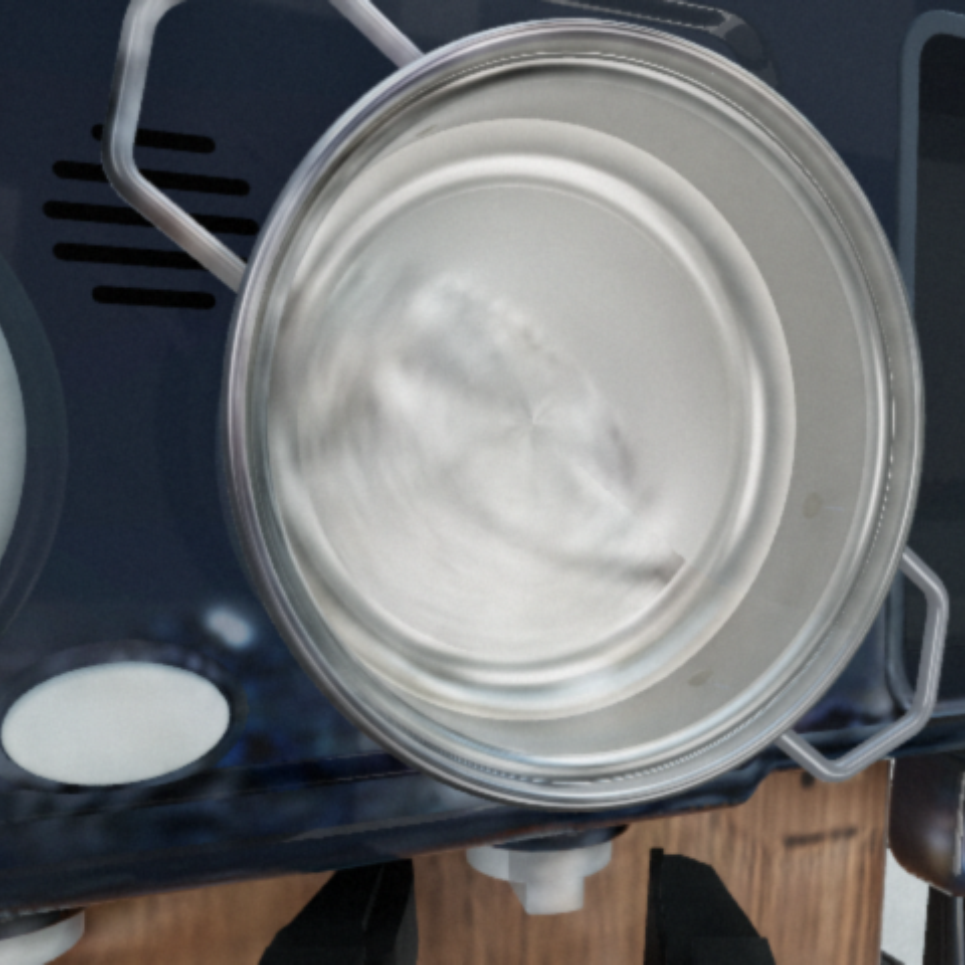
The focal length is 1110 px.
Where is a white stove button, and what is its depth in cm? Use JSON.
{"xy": [169, 728], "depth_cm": 15.9}
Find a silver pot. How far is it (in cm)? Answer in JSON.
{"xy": [531, 356], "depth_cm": 17.1}
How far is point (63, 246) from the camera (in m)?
0.15
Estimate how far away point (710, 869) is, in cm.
19.2
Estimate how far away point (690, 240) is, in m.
0.18
